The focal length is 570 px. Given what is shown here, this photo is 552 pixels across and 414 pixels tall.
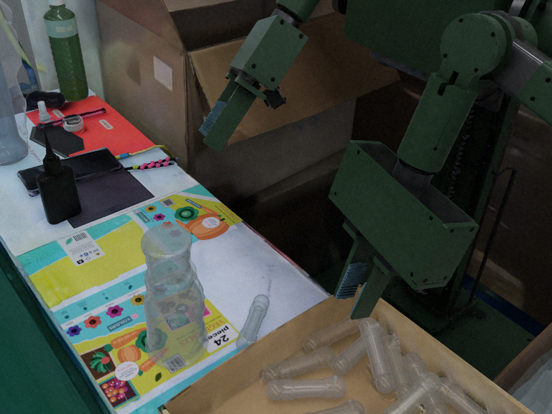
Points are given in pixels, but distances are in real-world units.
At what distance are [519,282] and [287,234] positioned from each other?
82.9 centimetres

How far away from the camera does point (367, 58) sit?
128.7 cm

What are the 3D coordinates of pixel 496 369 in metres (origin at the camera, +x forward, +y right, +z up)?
(1.344, 0.521, -0.383)

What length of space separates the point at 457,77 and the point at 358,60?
0.816m

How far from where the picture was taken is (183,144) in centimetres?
119.7

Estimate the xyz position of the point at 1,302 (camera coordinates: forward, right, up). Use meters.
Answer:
(0.825, -0.395, -0.138)

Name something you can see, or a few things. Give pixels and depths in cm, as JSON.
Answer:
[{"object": "black phone", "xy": [80, 162], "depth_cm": 107.1}, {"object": "green bottle", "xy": [58, 18], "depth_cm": 116.7}]

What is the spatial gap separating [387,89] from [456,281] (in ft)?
2.726

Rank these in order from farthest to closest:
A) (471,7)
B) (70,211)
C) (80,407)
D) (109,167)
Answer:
(109,167) → (70,211) → (471,7) → (80,407)

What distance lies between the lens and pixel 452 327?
1.446m

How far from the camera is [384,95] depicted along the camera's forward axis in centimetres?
197.3

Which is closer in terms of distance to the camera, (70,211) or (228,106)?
(228,106)

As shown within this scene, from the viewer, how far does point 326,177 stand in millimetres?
1463

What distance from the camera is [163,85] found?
117.2 centimetres

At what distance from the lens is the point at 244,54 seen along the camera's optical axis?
67.9 centimetres

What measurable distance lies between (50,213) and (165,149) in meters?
0.294

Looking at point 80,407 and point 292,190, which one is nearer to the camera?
point 80,407

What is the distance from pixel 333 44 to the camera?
1245 millimetres
